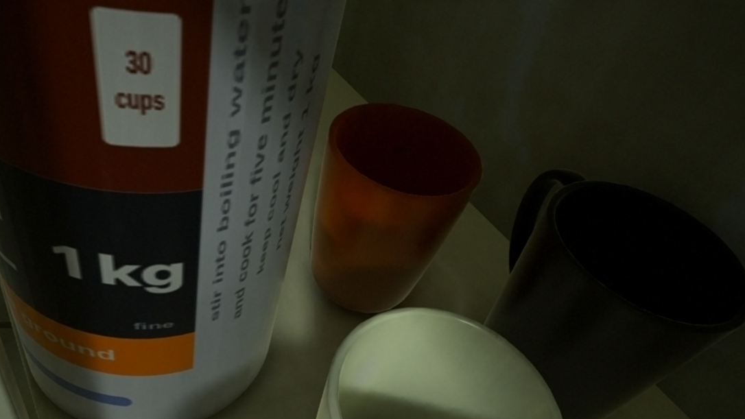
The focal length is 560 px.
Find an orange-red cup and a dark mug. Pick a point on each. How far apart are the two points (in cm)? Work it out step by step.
Orange-red cup: at (366, 196), depth ≈ 26.4 cm
Dark mug: at (630, 256), depth ≈ 29.0 cm
Offset across the image ≈ 14.0 cm
Depth offset = 29.0 - 26.4 = 2.6 cm
Straight-line distance = sqrt(offset across the image^2 + depth offset^2) = sqrt(14.0^2 + 2.6^2) = 14.2 cm
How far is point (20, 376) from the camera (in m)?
0.679
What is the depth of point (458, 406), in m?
0.233
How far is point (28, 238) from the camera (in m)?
0.177
